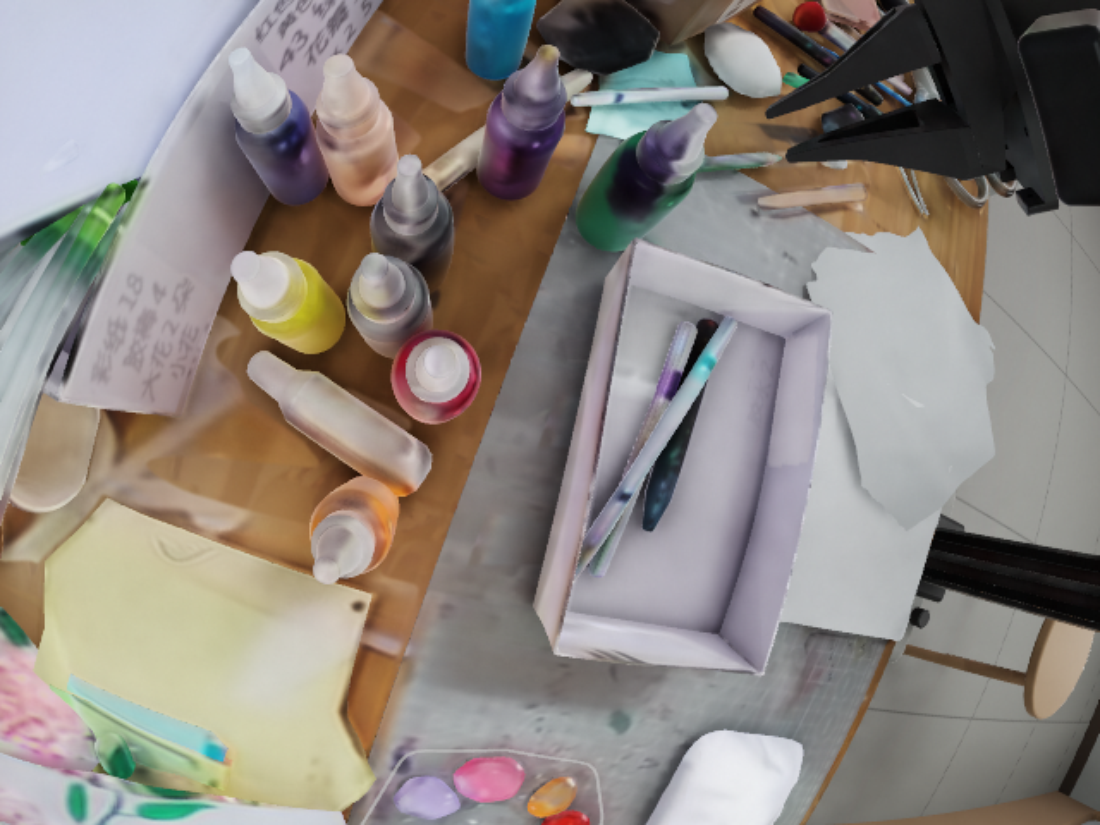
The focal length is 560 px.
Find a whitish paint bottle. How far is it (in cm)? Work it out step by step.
Position in the image: (394, 446)
Edge pixels: (319, 445), (353, 395)
Size in the image = √((353 - 319)² + (445 - 395)²) = 60 px
Physical size ≈ 2.7 cm
Distance from the camera = focal length · physical size / size in the image = 560 · 2.7 / 60 = 25.2 cm
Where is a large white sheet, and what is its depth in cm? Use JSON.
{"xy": [899, 463], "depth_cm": 29.6}
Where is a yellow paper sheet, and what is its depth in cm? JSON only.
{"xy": [298, 635], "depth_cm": 23.8}
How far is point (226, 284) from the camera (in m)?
0.230
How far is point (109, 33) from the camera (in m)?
0.117
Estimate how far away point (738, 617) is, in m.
0.263
